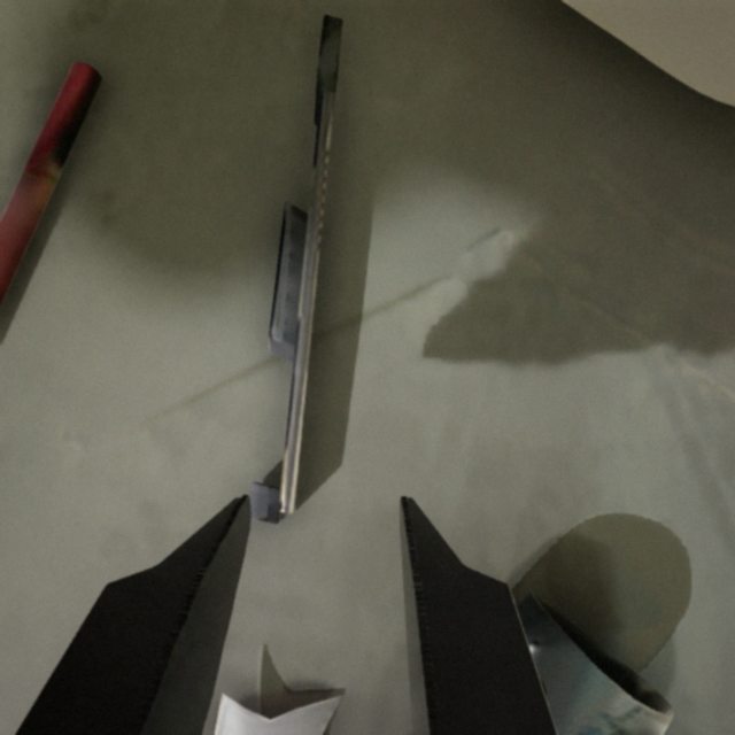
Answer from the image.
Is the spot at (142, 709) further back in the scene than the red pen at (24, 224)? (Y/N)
N
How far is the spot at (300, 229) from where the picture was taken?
7 inches
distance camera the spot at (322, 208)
6 inches
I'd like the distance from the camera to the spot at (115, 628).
3 inches
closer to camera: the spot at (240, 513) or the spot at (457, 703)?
The spot at (457, 703)
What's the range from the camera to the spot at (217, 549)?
4 inches
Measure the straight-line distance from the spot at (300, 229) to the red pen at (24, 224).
3 inches
